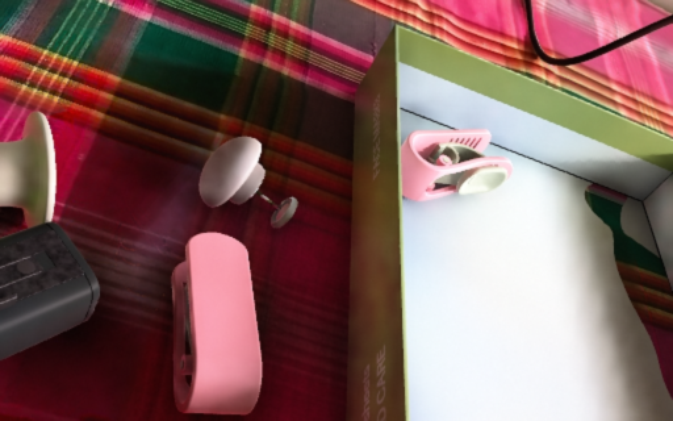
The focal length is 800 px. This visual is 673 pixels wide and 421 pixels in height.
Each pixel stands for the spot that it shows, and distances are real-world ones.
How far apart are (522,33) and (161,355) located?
0.301m

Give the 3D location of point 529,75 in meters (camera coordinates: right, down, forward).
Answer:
(0.099, -0.069, 0.413)

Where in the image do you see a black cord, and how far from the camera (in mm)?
[657, 24], 365 mm

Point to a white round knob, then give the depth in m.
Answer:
[230,176], 0.248 m

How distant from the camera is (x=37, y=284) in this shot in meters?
0.194

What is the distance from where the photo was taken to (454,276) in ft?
0.950

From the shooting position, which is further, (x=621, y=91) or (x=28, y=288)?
(x=621, y=91)

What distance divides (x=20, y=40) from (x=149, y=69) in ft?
0.148

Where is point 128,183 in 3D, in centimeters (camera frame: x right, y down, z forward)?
(-6.7, -0.9, 25.7)

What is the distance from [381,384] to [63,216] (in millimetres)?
106

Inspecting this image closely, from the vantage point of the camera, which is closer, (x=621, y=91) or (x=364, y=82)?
(x=364, y=82)

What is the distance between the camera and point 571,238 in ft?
1.101

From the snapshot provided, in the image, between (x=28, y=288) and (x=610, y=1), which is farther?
(x=610, y=1)

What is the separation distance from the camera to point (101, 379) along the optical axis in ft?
0.689

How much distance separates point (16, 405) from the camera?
0.196 meters

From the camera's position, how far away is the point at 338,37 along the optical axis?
364 mm

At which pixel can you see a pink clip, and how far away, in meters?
(217, 267), 0.223 meters

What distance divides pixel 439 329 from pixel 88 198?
0.122m

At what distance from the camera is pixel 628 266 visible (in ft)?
1.116

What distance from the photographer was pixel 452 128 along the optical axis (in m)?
0.351
